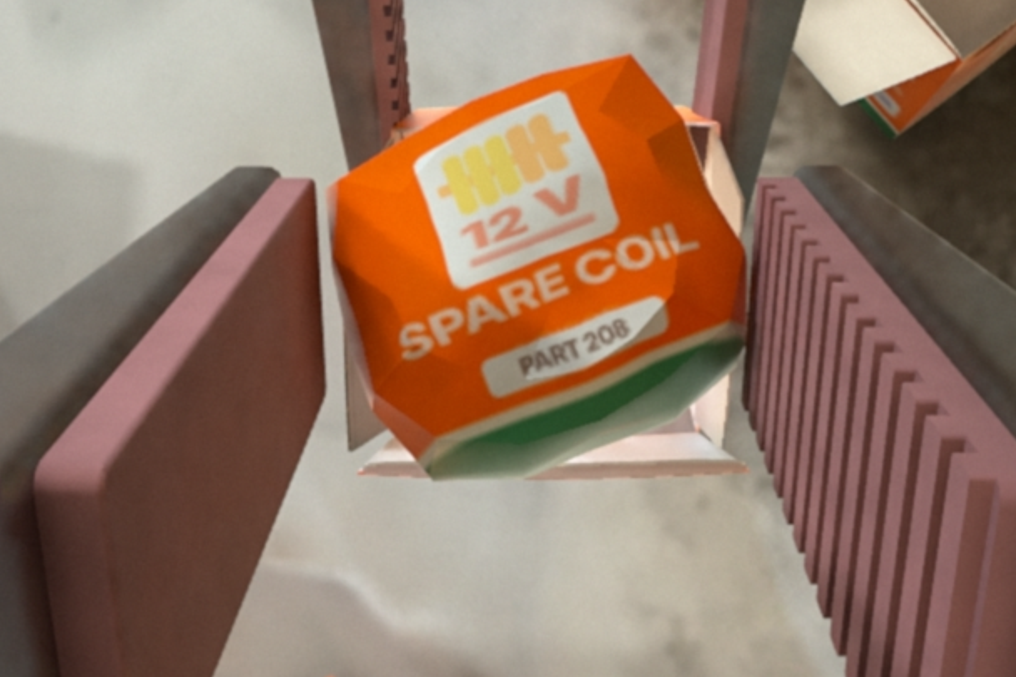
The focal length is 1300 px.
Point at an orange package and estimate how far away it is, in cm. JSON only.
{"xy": [542, 198], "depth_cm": 9.9}
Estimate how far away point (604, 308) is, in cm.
10.0
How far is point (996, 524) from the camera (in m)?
0.053
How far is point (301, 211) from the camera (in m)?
0.100
